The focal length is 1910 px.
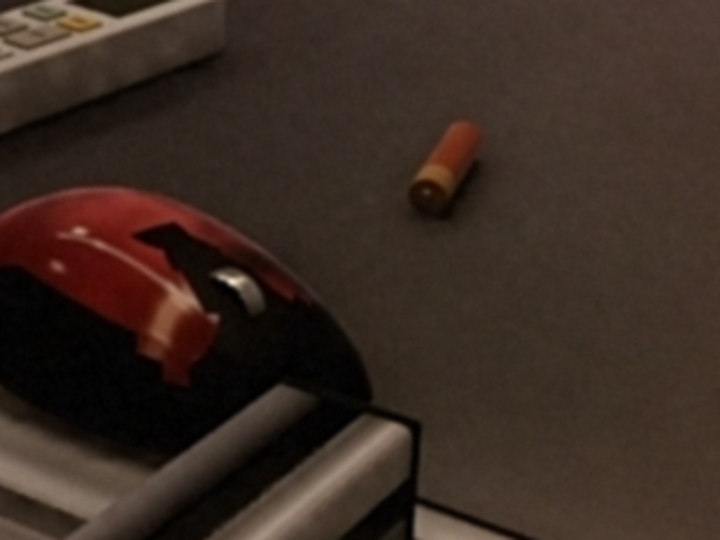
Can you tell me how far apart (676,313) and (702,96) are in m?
0.152

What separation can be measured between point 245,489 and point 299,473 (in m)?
0.014

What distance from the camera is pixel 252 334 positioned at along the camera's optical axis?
384 millimetres

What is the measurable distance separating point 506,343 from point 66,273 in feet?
0.336

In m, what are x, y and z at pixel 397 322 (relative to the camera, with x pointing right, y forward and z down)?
(0.009, 0.438, 0.012)

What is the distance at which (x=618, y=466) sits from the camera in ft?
1.265

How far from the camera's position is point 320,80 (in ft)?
1.897

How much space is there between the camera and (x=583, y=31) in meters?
0.633

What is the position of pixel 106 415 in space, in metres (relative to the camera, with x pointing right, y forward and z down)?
(-0.050, 0.380, 0.029)

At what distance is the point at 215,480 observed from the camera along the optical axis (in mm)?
328

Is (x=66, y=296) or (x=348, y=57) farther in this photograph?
(x=348, y=57)

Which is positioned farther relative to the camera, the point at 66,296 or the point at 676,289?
the point at 676,289

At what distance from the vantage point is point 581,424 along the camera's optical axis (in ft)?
1.312

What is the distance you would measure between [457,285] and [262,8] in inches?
8.25

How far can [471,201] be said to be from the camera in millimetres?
502

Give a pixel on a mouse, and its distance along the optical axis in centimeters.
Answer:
(150, 303), 38.3 centimeters

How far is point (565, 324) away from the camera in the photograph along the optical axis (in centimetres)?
44.1
